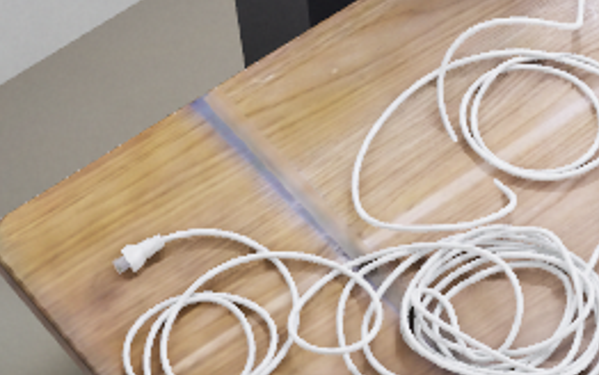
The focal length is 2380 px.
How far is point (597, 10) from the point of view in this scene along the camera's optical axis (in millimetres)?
2079

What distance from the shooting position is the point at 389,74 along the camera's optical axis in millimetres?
2054

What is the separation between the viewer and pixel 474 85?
202.9 centimetres

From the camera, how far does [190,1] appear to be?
330.2cm

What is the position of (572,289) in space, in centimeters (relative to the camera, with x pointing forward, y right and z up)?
(190.2, 21.8, -8.1)

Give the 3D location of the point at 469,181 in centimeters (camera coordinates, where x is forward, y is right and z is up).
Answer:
(197.6, 14.1, 0.5)

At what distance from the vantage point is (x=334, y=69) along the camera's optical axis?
6.764ft

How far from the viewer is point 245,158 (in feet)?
6.593

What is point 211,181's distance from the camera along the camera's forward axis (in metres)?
1.998

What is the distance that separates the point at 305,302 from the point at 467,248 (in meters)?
0.138

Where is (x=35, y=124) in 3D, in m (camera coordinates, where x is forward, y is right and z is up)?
(3.188, -0.354, 0.084)

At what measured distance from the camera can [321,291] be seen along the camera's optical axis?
1.920m

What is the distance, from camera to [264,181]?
6.539 feet

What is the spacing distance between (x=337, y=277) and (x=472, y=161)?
0.160m

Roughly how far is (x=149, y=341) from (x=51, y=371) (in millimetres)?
1077
